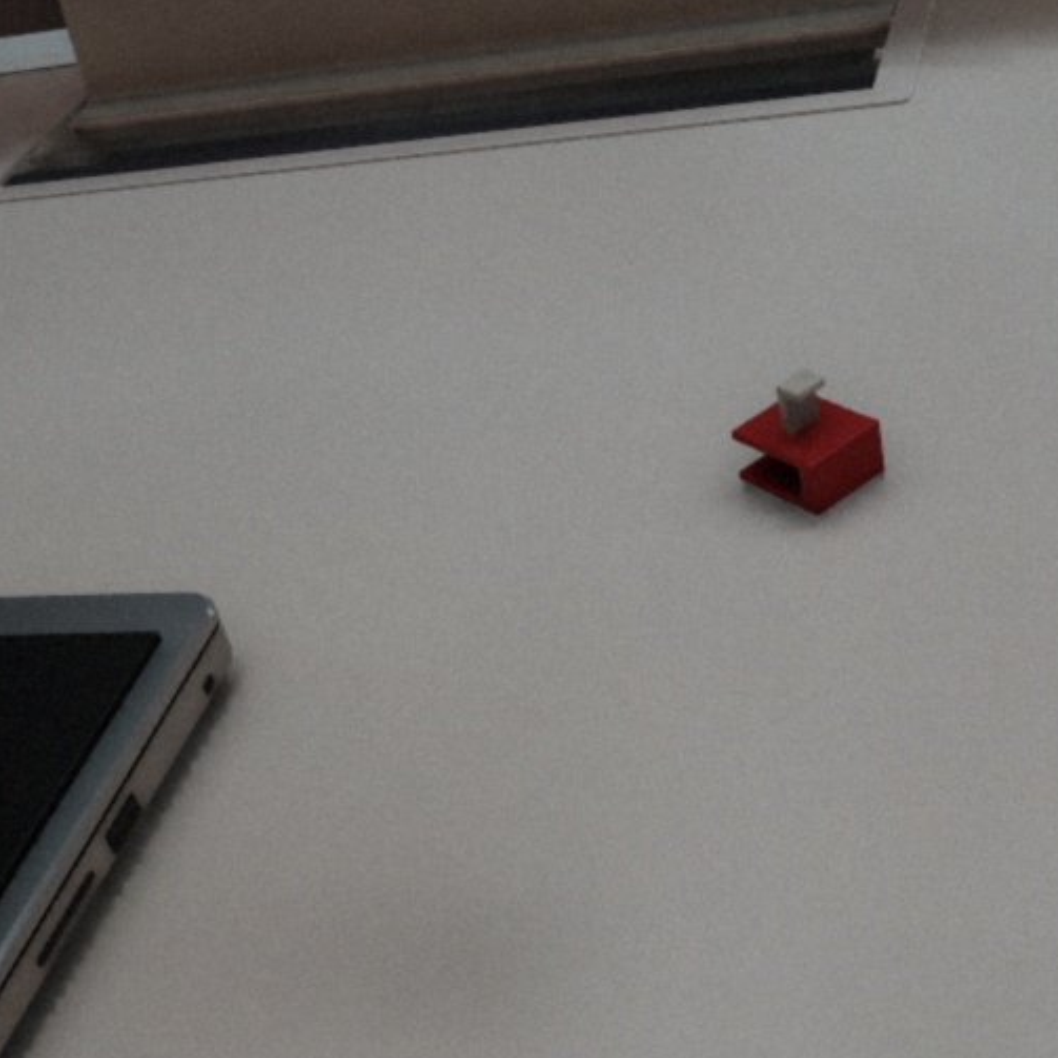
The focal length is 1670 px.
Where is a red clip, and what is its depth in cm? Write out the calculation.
Pixel: (838, 459)
Edges: (769, 491), (849, 408)
Apparent span = sqrt((849 - 769)**2 + (491 - 408)**2) = 115 px
Real span ~ 2.8 cm
Distance from the camera = focal length * real span / apparent span = 1670 * 2.8 / 115 = 40.7 cm
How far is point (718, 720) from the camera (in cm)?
36.1
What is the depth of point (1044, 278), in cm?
47.1
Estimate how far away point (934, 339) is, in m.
0.459
